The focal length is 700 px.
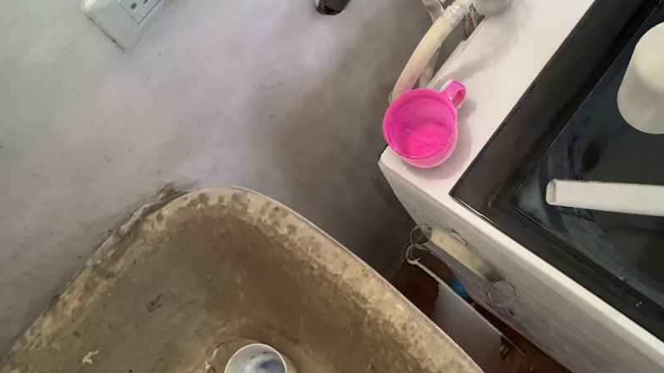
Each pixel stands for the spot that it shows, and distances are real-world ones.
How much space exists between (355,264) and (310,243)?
57mm

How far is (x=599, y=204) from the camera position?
708mm

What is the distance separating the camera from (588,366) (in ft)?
3.739

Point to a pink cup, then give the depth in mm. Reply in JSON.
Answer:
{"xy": [408, 125], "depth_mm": 789}

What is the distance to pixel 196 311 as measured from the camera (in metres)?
0.869

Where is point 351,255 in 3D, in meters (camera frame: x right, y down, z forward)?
(0.021, 0.075, 0.754)

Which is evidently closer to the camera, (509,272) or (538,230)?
(538,230)

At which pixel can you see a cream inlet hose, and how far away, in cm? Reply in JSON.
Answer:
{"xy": [441, 23], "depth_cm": 70.3}

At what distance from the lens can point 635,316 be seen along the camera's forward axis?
67.9cm

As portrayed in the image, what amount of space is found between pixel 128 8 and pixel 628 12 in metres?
0.530

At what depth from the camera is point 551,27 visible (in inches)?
30.89

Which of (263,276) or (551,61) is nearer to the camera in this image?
(551,61)

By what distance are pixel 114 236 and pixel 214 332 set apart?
6.85 inches

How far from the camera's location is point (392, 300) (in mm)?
719

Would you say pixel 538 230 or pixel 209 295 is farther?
pixel 209 295

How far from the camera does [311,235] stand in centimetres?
76.6

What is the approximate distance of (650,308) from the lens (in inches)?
26.93

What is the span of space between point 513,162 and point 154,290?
1.465 ft

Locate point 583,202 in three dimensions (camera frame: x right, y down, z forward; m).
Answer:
(0.259, 0.016, 0.713)
